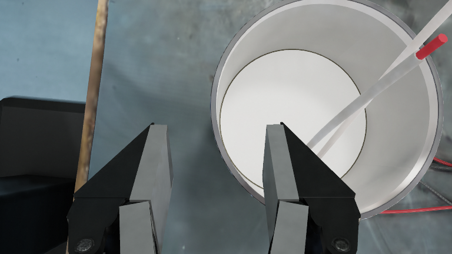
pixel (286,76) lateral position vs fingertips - 0.04m right
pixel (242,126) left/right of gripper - right
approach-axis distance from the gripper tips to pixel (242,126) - 0.09m
